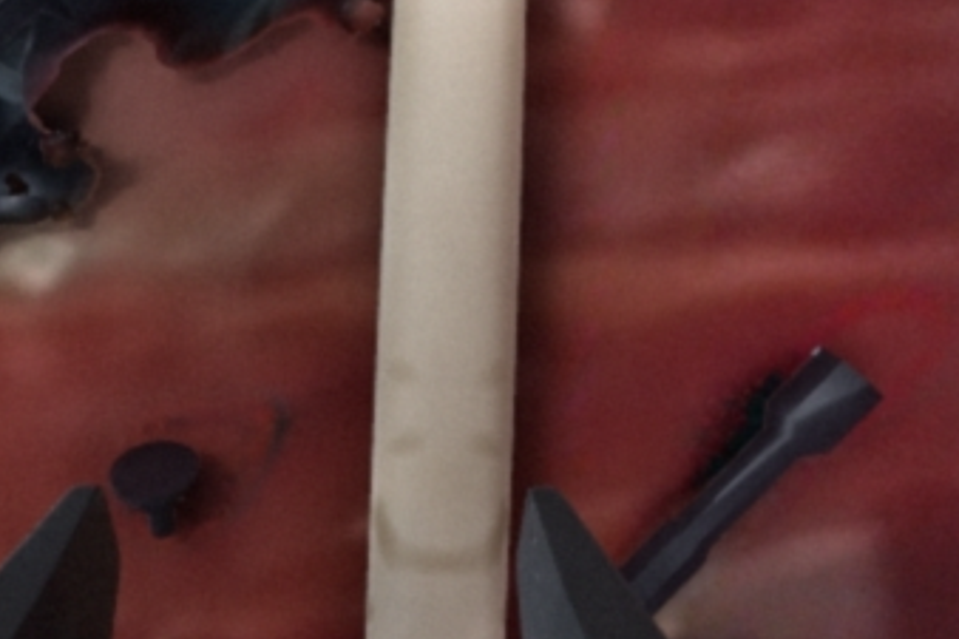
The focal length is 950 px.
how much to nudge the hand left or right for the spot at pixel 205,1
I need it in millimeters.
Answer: 18 left
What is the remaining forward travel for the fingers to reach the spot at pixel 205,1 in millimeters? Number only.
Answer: 71
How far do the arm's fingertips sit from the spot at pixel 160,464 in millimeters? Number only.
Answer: 50
